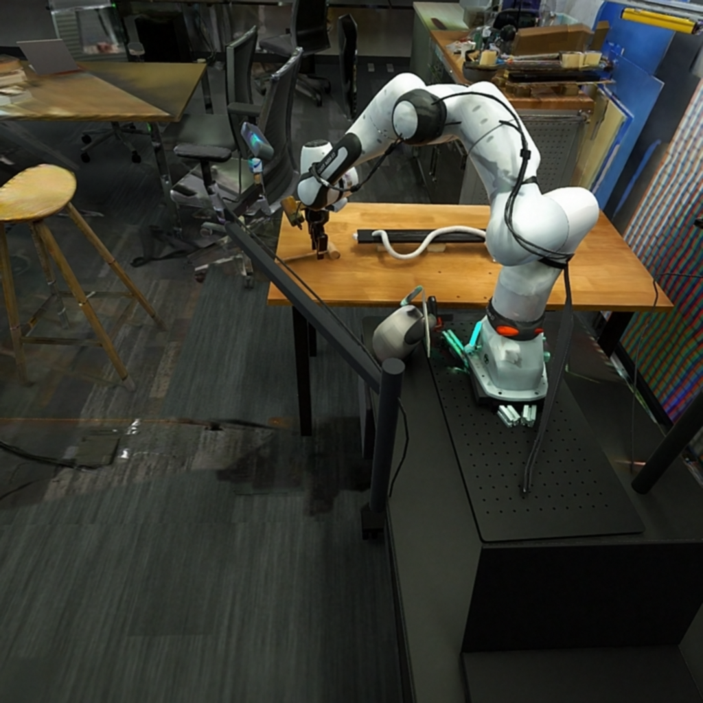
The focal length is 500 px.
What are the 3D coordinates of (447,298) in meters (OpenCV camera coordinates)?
(0.283, -0.157, 1.477)

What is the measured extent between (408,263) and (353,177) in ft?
1.195

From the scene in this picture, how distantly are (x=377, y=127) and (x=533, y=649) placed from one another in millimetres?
1045

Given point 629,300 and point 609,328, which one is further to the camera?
point 609,328

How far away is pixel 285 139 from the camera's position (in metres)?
2.575

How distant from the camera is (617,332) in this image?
1.621 meters

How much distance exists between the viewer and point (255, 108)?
2594mm

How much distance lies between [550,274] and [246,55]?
2.577 m

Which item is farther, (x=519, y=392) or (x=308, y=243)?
(x=308, y=243)

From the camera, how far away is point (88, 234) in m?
1.959

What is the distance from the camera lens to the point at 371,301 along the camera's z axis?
1.460 m

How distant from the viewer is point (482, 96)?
0.925 meters

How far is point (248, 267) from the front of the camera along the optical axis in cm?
264.8

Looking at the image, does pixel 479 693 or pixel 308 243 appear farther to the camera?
pixel 308 243

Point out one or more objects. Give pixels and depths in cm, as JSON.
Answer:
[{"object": "rounded grey shell", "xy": [401, 346], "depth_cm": 111.1}, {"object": "stool", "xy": [25, 191], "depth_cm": 179.0}, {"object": "white rope", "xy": [432, 234], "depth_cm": 159.2}]

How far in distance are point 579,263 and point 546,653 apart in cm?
123.3

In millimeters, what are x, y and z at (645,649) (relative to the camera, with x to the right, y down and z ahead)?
(449, 456, 763)

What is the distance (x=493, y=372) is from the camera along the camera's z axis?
1.085 metres
